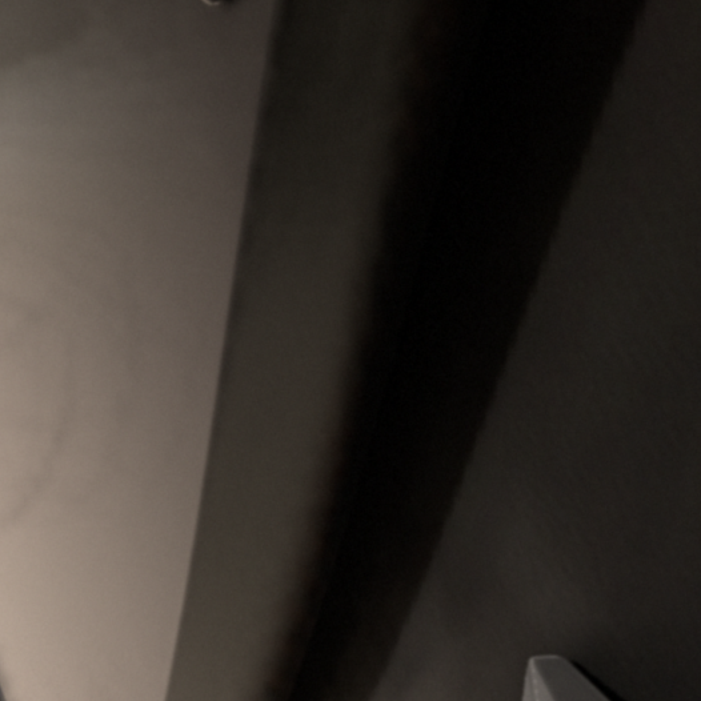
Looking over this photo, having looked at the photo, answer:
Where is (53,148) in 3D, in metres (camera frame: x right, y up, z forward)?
(-0.029, 0.020, 0.122)

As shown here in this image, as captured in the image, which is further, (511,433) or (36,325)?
(36,325)

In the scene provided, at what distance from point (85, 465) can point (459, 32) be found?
3.22 inches

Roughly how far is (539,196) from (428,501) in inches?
1.51

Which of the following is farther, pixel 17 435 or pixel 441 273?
pixel 17 435

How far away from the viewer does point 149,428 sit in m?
0.119

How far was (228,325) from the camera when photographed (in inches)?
3.81

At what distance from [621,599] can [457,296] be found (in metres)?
0.029

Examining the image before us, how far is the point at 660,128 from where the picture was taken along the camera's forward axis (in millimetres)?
83

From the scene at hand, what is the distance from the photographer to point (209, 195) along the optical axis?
0.093 metres

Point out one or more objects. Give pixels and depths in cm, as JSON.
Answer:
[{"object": "black laptop back cover", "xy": [200, 221], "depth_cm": 9.6}]

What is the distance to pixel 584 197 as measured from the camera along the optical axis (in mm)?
92

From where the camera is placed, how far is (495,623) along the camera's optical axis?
4.61 inches

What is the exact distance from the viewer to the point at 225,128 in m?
0.087

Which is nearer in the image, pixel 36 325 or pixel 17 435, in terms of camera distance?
pixel 36 325

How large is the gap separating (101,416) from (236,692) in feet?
0.112

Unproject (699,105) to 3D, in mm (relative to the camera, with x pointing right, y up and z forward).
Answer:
(22, 15, 80)

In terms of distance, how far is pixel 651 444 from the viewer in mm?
92
